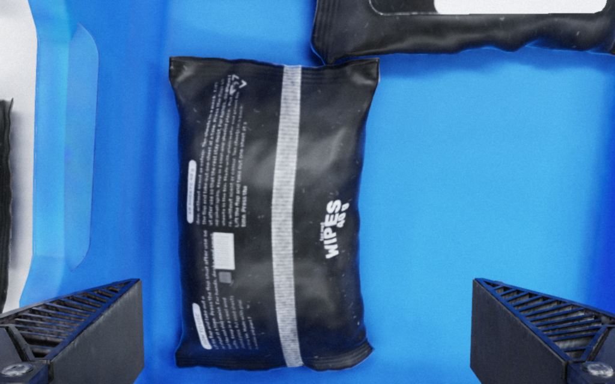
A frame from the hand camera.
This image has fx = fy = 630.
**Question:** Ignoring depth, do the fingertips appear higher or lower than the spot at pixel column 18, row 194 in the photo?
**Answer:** lower

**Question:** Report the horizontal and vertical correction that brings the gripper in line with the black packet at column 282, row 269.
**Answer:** left 0.9 centimetres, up 0.1 centimetres

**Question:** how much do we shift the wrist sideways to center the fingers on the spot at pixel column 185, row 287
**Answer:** left 4.7 centimetres

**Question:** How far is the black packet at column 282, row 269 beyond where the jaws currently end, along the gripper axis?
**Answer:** 3.9 centimetres

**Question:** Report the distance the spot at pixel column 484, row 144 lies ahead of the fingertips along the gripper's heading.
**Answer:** 7.7 centimetres

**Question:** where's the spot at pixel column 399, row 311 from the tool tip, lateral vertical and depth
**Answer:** right 4.0 centimetres, down 2.7 centimetres, forward 7.6 centimetres

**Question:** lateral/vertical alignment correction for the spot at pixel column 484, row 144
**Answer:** right 7.5 centimetres, up 4.6 centimetres

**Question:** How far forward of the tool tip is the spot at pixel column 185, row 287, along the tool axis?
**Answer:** 4.7 centimetres

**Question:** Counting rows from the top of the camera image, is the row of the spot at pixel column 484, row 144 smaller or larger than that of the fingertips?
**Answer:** smaller

